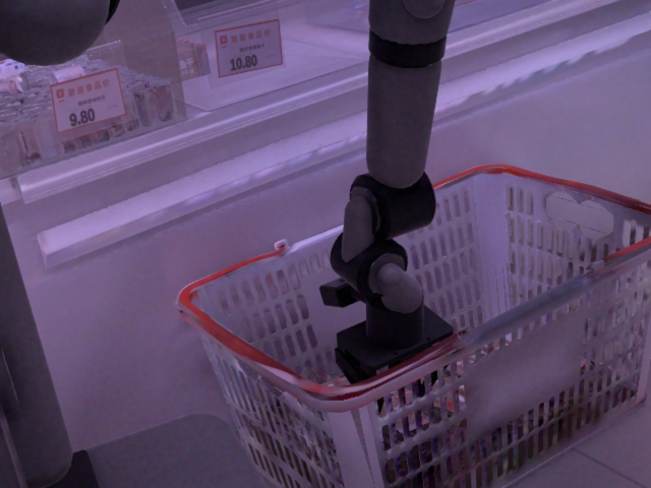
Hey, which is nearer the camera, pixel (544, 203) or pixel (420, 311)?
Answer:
Pixel (420, 311)
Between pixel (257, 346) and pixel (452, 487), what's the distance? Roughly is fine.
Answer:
1 foot
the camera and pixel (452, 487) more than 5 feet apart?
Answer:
No
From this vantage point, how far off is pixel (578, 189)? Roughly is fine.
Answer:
4 feet
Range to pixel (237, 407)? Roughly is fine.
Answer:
4 feet
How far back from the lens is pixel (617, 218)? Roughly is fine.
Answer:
4 feet
